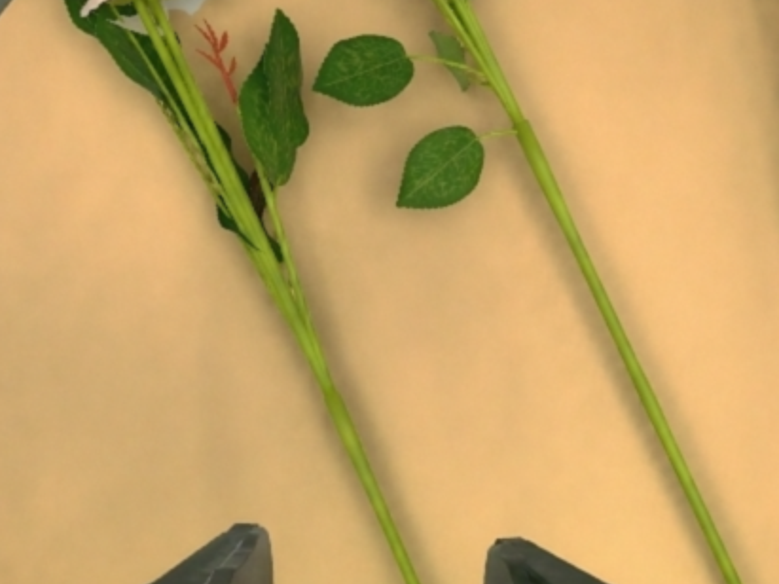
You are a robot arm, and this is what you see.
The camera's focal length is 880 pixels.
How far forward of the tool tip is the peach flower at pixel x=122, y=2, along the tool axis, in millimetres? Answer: 202 mm
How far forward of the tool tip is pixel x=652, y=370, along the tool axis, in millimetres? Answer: 130 mm
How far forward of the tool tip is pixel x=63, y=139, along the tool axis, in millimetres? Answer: 188 mm
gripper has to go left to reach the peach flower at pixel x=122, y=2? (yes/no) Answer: yes
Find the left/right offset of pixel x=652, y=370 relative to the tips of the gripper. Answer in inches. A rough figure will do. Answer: right by 4 in
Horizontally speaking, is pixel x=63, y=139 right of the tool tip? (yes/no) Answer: no
